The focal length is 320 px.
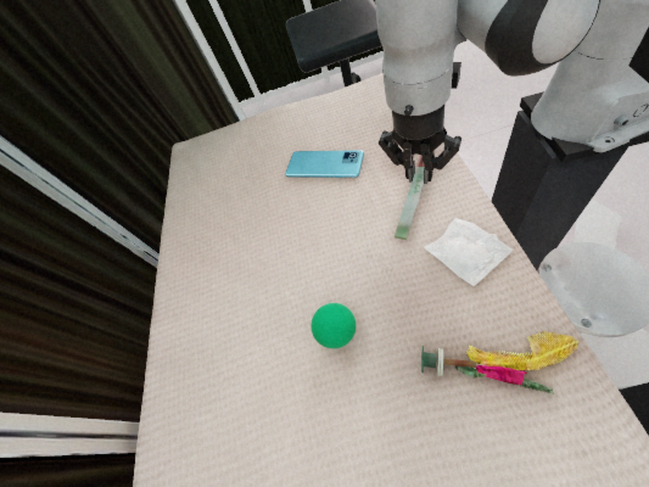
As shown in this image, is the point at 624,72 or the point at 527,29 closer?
the point at 527,29

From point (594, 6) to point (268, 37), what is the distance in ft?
6.323

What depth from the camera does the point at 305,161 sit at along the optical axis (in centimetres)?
68.5

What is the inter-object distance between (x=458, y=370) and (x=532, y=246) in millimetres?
584

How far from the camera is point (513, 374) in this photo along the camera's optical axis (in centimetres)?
37.7

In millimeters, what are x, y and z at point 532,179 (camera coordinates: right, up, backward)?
(427, 131, -621)

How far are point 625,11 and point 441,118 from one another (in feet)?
0.825

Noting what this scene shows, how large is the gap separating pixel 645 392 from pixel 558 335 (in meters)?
0.207

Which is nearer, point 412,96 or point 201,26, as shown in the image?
point 412,96

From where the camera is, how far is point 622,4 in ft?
1.230

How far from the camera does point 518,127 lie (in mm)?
631

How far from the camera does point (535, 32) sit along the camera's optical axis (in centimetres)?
27.4

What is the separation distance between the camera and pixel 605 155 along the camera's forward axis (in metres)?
0.549

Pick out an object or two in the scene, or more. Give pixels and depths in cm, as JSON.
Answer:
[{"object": "white packet", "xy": [473, 242], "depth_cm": 48.6}, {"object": "green ball", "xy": [337, 324], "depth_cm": 42.4}, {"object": "light blue smartphone", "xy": [336, 163], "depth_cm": 65.7}]

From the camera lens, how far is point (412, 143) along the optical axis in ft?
1.628

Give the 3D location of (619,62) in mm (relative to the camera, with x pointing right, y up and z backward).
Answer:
(418, 256, -423)

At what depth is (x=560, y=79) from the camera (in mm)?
493

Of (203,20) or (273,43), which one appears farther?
(273,43)
